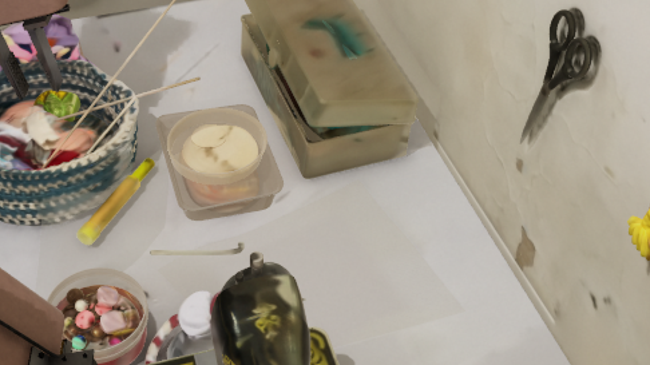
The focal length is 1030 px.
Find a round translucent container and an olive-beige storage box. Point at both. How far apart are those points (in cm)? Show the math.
Round translucent container: pixel (207, 154), depth ≈ 121.7 cm
Olive-beige storage box: pixel (290, 55), depth ≈ 124.6 cm
Offset across the image ≈ 15.4 cm
Depth offset = 124.6 − 121.7 = 2.9 cm
Distance = √(offset across the image² + depth offset²) = √(15.4² + 2.9²) = 15.7 cm
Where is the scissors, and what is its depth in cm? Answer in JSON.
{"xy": [573, 44], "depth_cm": 93.4}
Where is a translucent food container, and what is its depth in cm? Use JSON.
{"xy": [228, 199], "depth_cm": 117.3}
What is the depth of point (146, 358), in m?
1.019
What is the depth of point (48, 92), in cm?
125.7
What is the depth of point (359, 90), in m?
1.211
